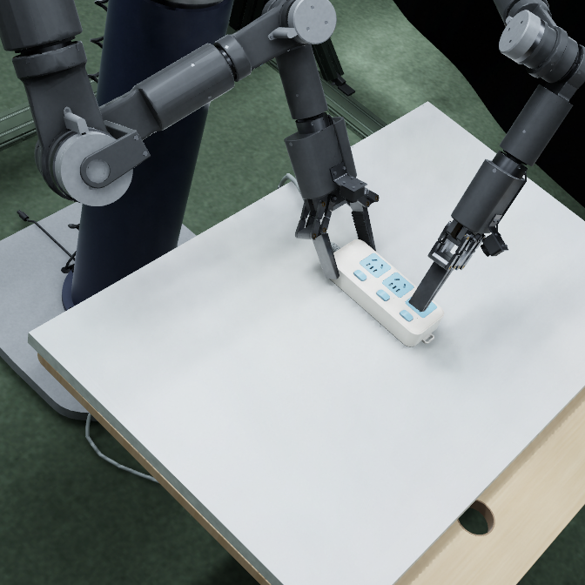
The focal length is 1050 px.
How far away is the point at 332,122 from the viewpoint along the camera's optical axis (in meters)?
1.35

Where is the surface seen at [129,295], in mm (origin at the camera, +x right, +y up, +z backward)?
(-203, -4, -1309)

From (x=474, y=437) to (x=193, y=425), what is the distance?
0.35m

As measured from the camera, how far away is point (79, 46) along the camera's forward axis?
1082mm

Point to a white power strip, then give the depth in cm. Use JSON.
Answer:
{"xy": [370, 287], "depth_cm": 137.2}

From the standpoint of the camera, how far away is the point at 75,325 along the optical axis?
126.2 cm

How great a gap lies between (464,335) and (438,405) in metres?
0.13

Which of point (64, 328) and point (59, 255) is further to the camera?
point (59, 255)

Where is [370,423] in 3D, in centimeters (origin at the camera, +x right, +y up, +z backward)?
(9.4, -15.8, -126.9)

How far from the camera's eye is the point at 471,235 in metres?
1.28

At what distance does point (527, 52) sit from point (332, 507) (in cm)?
56.4

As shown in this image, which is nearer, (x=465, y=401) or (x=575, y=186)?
(x=465, y=401)

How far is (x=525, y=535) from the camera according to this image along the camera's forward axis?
4.075 feet

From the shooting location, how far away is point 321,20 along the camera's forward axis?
1.22m

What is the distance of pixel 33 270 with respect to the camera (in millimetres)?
2060

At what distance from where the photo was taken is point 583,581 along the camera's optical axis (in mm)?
1946

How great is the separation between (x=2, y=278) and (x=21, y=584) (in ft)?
1.99
